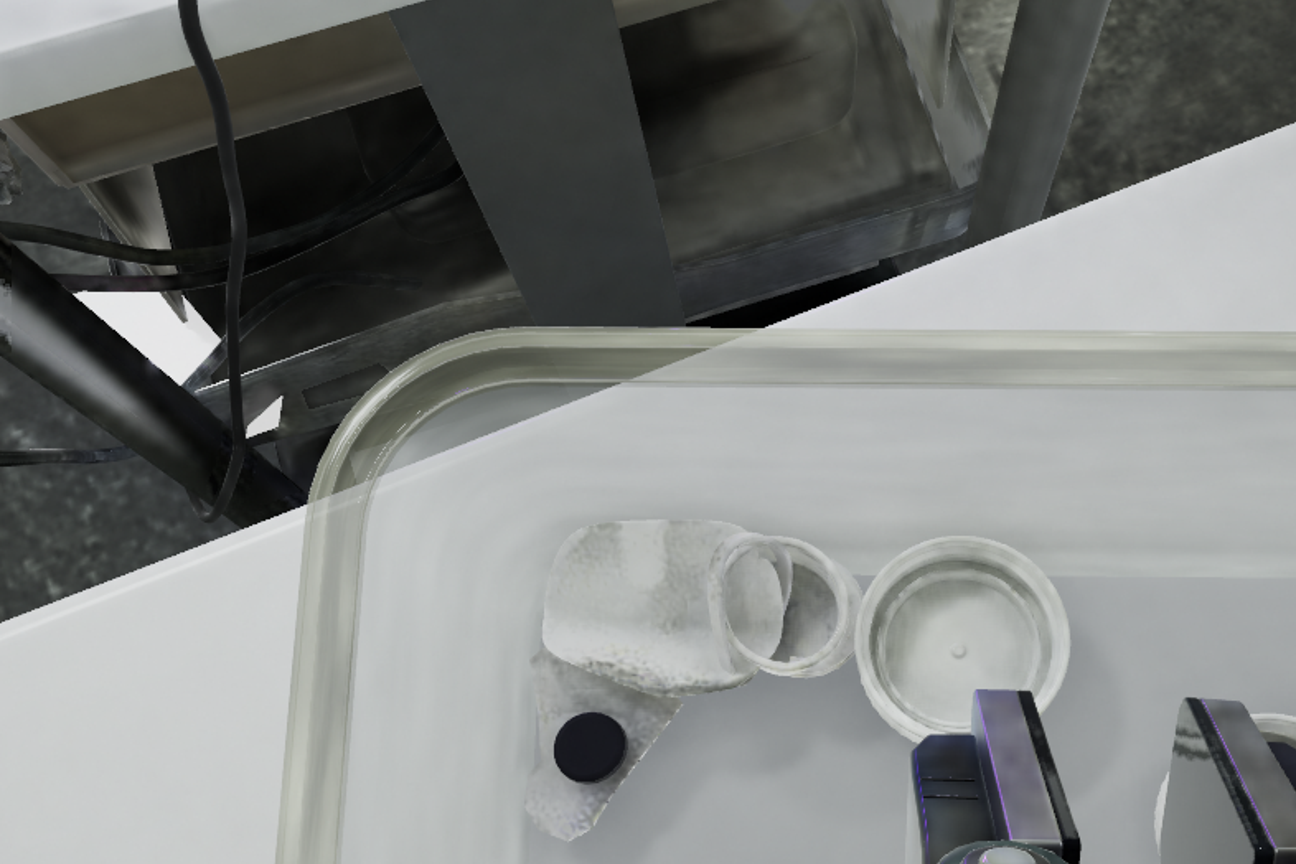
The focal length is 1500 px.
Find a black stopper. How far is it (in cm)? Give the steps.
Pixel: (576, 752)
Edge pixels: (564, 774), (616, 722)
Size in pixels = sqrt((616 - 564)^2 + (774 - 722)^2) = 74 px
Real size: about 1.1 cm
Depth = focal length * real size / size in pixels = 1500 * 1.1 / 74 = 22.3 cm
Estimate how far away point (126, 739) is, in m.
0.23
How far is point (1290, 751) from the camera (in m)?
0.16
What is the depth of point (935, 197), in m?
0.98
